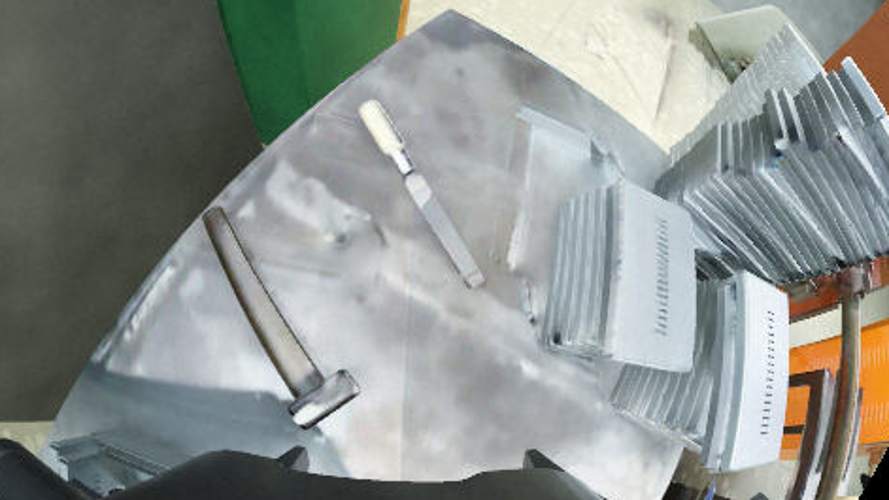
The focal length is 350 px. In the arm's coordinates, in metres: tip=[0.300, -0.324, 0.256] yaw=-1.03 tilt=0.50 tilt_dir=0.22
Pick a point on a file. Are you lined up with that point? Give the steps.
File: at (380, 119)
Spot straight below the gripper: (386, 408)
Gap right in the picture ≈ -0.020 m
Gap up in the picture ≈ 0.294 m
Picture right, in the arm's axes = (cos(yaw), sin(yaw)) = (cos(-1.03), sin(-1.03)) = (0.515, -0.857)
Picture up, in the arm's axes = (-sin(yaw), cos(yaw)) = (0.857, 0.515)
Move = gap right × picture right + gap up × picture up = -0.020 × (0.515, -0.857) + 0.294 × (0.857, 0.515) = (0.242, 0.169) m
New position = tip + move = (0.300, -0.324) + (0.242, 0.169) = (0.542, -0.155) m
Length of the move = √(0.242² + 0.169²) = 0.295 m
Lined up (within 0.02 m)? 0.295 ≥ 0.02, so no
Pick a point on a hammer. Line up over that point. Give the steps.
Hammer: at (331, 397)
Spot straight below the gripper: (386, 408)
Gap right in the picture ≈ -0.048 m
Gap up in the picture ≈ 0.012 m
Picture right, in the arm's axes = (cos(yaw), sin(yaw)) = (cos(-1.03), sin(-1.03)) = (0.515, -0.857)
Picture up, in the arm's axes = (-sin(yaw), cos(yaw)) = (0.857, 0.515)
Move = gap right × picture right + gap up × picture up = -0.048 × (0.515, -0.857) + 0.012 × (0.857, 0.515) = (-0.014, 0.047) m
New position = tip + move = (0.300, -0.324) + (-0.014, 0.047) = (0.286, -0.277) m
Length of the move = √((-0.014)² + 0.047²) = 0.049 m
Lined up before the move (within 0.02 m)? 0.049 ≥ 0.02, so no
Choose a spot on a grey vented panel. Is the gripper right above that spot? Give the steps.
Grey vented panel: at (755, 448)
Spot straight below the gripper: (386, 408)
Gap right in the picture ≈ 0.288 m
Gap up in the picture ≈ -0.069 m
Picture right, in the arm's axes = (cos(yaw), sin(yaw)) = (cos(-1.03), sin(-1.03)) = (0.515, -0.857)
Picture up, in the arm's axes = (-sin(yaw), cos(yaw)) = (0.857, 0.515)
Move = gap right × picture right + gap up × picture up = 0.288 × (0.515, -0.857) + (-0.069) × (0.857, 0.515) = (0.089, -0.282) m
New position = tip + move = (0.300, -0.324) + (0.089, -0.282) = (0.389, -0.606) m
Length of the move = √(0.089² + (-0.282)²) = 0.296 m
Lined up (within 0.02 m)? 0.296 ≥ 0.02, so no
